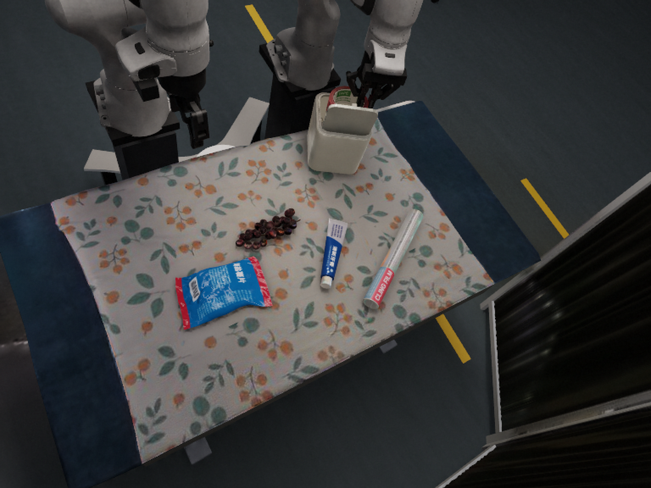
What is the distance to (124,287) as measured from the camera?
3.418 feet

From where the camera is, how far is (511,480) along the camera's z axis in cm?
119.7

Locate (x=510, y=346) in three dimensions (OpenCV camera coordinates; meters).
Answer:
(0.669, 0.372, 1.752)

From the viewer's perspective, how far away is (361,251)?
1.20 m

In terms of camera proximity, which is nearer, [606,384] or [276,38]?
[606,384]

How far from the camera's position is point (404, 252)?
1190mm

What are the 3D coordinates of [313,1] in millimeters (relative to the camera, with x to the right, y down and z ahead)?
(-29, -580, 1159)

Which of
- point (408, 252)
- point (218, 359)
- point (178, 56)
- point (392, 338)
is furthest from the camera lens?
point (408, 252)

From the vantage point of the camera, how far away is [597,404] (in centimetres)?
126.1

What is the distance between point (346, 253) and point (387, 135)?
16.78 inches

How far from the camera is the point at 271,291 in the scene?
1105 mm

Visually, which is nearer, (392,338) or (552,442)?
(392,338)

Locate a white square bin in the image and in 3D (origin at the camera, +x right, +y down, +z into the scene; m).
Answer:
(339, 137), at (0.034, -0.258, 1.175)

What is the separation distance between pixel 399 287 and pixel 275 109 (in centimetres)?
74.0

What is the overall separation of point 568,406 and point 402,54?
1076 mm

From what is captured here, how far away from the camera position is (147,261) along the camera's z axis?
108.1 cm

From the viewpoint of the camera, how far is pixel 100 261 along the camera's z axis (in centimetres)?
105.9

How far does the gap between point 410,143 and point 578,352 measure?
767mm
